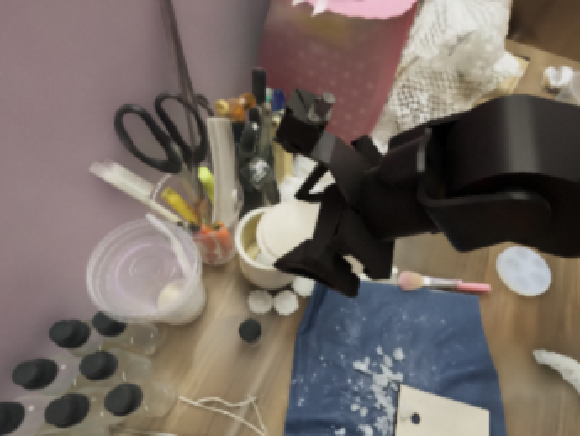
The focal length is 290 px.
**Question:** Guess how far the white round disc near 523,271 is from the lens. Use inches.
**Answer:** 15.3 inches

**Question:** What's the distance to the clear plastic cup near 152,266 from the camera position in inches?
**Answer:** 10.3 inches

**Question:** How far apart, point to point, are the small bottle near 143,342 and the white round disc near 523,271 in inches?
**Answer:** 19.0 inches

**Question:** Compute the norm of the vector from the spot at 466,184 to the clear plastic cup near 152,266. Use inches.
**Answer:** 9.8 inches

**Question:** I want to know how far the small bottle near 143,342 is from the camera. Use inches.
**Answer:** 11.6 inches

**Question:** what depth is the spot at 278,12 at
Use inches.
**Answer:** 15.1 inches

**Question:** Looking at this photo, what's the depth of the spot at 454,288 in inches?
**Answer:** 14.7 inches

